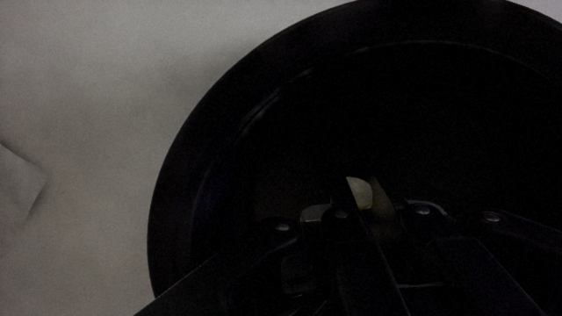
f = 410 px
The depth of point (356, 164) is one hundred eighty-three millimetres.
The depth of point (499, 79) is one hundred forty-eight millimetres.
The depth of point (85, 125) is two hundred twenty-seven millimetres.
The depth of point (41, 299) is two hundred sixty-four millimetres.
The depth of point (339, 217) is one hundred twenty-three millimetres.
